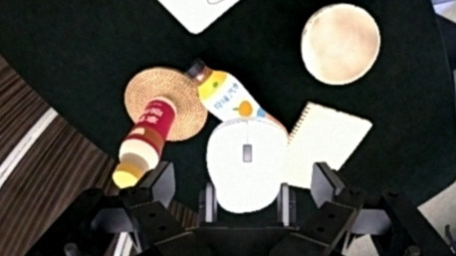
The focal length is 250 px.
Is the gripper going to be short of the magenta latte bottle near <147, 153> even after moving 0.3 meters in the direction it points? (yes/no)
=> No.
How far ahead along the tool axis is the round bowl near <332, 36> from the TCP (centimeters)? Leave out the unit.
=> 22
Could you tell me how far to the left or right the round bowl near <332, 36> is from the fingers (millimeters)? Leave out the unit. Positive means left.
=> -136
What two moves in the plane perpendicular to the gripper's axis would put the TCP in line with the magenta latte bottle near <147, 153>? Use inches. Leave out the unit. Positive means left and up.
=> [+5, -2]
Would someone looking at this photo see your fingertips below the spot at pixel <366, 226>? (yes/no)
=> No.
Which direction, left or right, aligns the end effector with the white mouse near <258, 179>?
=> right
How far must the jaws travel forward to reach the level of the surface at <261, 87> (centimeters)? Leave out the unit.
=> 27
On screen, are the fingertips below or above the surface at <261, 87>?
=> Below.
